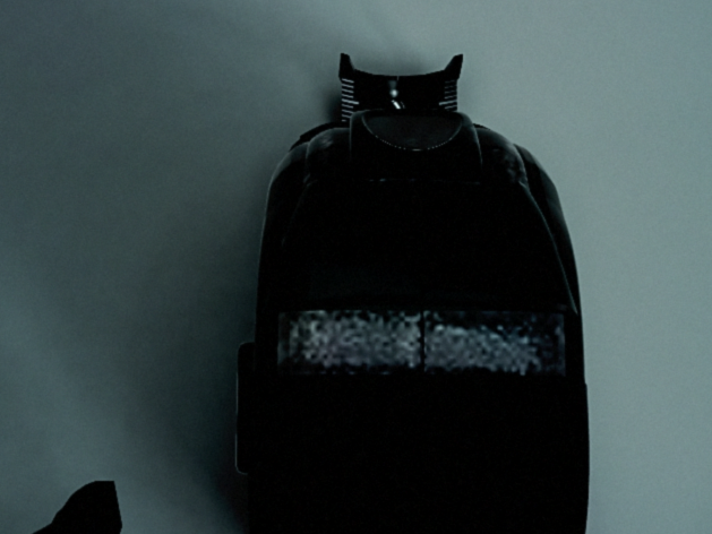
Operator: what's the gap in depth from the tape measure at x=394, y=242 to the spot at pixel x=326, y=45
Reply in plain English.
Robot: The spot at pixel x=326, y=45 is 8.6 centimeters farther back.
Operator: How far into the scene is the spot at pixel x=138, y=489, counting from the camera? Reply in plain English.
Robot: 19.8 centimeters or so.
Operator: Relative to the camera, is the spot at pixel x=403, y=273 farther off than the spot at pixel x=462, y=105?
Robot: no
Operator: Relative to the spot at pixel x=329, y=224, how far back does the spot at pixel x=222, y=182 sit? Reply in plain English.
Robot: About 8.1 centimeters further away.
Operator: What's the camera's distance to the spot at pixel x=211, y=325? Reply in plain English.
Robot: Its depth is about 20.2 centimeters.
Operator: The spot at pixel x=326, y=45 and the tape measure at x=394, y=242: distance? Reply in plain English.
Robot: Straight line: 9.7 centimeters.
